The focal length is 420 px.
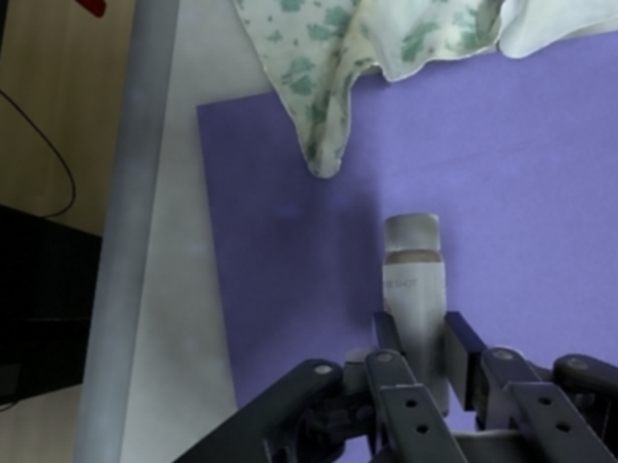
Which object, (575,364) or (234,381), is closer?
(575,364)

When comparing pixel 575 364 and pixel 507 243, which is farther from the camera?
pixel 507 243

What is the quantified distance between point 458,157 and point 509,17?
0.251ft

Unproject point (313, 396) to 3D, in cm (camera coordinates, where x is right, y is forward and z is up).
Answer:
(0.1, 10.4, -4.3)

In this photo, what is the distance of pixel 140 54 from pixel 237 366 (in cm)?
19.8

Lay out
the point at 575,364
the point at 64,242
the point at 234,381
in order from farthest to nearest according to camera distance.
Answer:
the point at 64,242
the point at 234,381
the point at 575,364

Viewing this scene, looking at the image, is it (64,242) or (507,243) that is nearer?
(507,243)

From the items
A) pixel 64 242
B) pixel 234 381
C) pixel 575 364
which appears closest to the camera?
pixel 575 364

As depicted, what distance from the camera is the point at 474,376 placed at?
4.88 inches

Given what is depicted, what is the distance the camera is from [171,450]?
22.5cm

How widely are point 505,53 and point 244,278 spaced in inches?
7.78

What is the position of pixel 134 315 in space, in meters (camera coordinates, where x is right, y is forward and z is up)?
(-0.098, 0.242, -0.050)

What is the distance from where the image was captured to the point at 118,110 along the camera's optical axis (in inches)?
42.15

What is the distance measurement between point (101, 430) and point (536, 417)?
0.773 ft

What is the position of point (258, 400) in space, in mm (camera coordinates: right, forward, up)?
(-12, 100, -42)

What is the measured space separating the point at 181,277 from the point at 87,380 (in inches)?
3.28

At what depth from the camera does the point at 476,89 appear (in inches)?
9.84

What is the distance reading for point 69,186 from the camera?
1.04 meters

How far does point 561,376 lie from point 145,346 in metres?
0.21

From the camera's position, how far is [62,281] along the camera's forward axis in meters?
0.39

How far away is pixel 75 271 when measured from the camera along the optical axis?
410 mm

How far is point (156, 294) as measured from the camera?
243mm

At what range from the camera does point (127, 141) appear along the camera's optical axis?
0.27 meters
